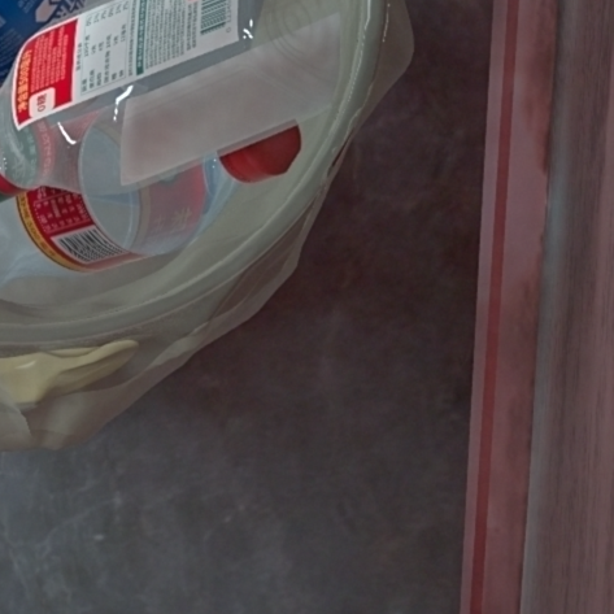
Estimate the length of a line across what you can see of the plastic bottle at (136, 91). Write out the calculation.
True size ≈ 7.1 cm
Edge pixels: (98, 1), (171, 174)
Size in the image = √((171 − 98)² + (174 − 1)²) = 188 px
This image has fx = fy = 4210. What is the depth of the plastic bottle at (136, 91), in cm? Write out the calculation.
Distance = focal length × true size / size in the image = 4210 × 7.1 / 188 = 159.0 cm
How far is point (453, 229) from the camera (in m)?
1.805
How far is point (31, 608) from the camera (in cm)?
177.9
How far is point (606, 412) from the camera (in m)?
1.504
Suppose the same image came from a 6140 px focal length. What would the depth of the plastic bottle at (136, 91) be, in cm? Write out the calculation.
Distance = focal length × true size / size in the image = 6140 × 7.1 / 188 = 231.9 cm
